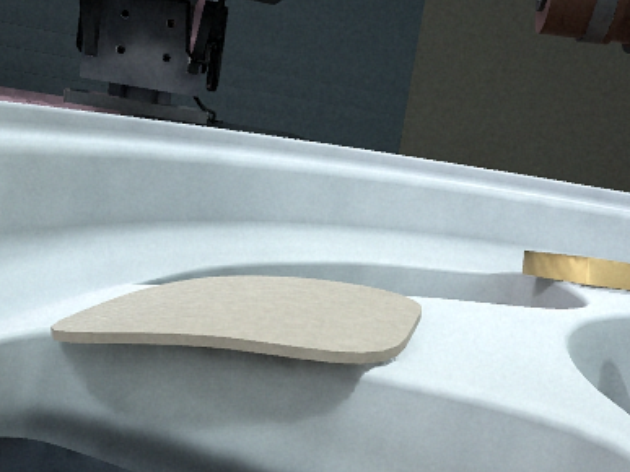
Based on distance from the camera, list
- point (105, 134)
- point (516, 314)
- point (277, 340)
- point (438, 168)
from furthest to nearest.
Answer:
point (438, 168) > point (105, 134) > point (516, 314) > point (277, 340)

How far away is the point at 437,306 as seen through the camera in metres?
0.169

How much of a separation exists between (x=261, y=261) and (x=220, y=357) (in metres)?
0.135

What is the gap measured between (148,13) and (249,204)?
2.149ft

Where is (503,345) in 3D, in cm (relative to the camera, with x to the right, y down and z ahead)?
(3.9, 2.2, 13.9)

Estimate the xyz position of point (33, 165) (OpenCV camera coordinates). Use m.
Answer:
(-0.080, -0.020, 0.204)

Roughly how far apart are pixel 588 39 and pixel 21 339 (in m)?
0.431

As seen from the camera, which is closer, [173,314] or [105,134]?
[173,314]

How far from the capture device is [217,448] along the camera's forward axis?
130 millimetres

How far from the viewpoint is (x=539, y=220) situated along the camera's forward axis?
1.129 ft

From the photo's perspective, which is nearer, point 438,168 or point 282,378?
point 282,378

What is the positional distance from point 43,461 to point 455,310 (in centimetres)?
12.8

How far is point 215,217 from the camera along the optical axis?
0.886ft

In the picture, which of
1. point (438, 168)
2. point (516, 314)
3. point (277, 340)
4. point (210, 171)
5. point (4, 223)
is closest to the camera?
point (277, 340)

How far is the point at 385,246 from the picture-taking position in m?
0.314

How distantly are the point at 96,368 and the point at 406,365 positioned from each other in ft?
0.203

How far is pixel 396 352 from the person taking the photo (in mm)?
126

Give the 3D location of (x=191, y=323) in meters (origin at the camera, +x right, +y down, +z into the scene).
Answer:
(-0.022, 0.016, 0.128)

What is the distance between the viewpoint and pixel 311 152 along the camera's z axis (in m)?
0.317

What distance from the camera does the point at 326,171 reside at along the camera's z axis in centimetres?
30.7

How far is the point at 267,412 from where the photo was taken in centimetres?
12.6

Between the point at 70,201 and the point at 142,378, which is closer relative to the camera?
the point at 142,378

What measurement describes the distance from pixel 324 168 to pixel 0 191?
0.477ft
